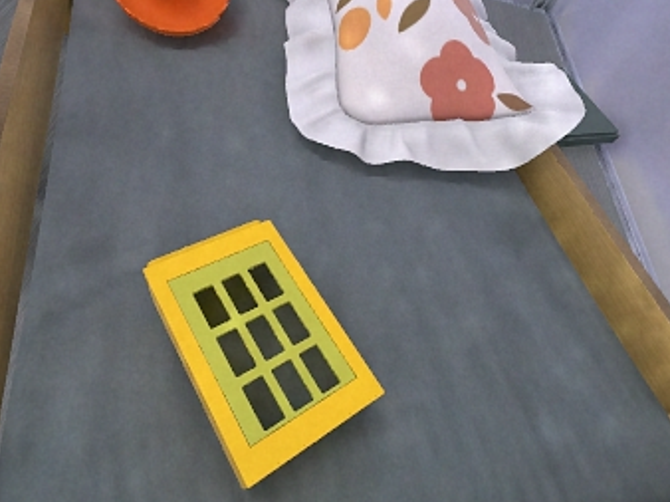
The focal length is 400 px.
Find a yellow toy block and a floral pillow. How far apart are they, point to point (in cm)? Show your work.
Yellow toy block: pixel (221, 262), depth: about 17.9 cm
Floral pillow: pixel (355, 50), depth: about 29.3 cm
Offset in the image plane: about 17.1 cm
Depth offset = 29.3 - 17.9 = 11.4 cm
Distance = sqrt(offset in the image plane^2 + depth offset^2) = sqrt(17.1^2 + 11.4^2) = 20.6 cm
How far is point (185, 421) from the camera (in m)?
0.175
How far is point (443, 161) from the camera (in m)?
0.285
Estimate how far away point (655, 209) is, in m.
0.424
